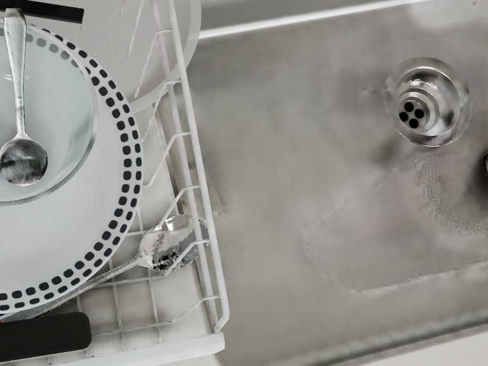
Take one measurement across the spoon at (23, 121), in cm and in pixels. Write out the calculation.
True span ≈ 14.6 cm
Endpoints: (23, 14), (23, 186)
Apparent span = 186 − 14 = 172 px
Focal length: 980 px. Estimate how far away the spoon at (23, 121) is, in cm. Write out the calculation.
Distance = focal length × true span ÷ apparent span = 980 × 14.6 ÷ 172 = 83.2 cm
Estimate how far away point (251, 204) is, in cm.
111.6
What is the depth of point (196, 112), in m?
1.128
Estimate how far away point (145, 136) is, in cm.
94.0
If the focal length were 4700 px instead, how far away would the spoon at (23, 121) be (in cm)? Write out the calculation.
Distance = focal length × true span ÷ apparent span = 4700 × 14.6 ÷ 172 = 399.0 cm
